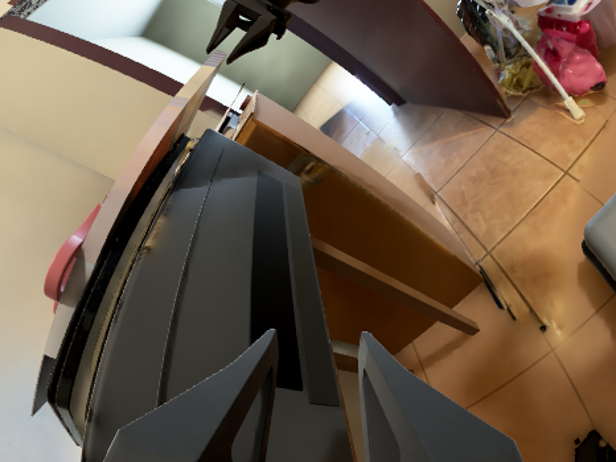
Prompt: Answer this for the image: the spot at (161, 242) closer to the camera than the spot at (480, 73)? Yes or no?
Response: Yes.

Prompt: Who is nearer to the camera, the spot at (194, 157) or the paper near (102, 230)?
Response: The paper near (102, 230).

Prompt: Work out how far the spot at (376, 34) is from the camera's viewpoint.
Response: Around 112.5 centimeters.

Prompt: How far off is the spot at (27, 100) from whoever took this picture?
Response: Around 68.4 centimeters.

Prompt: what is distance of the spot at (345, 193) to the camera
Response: Around 61.6 centimeters.

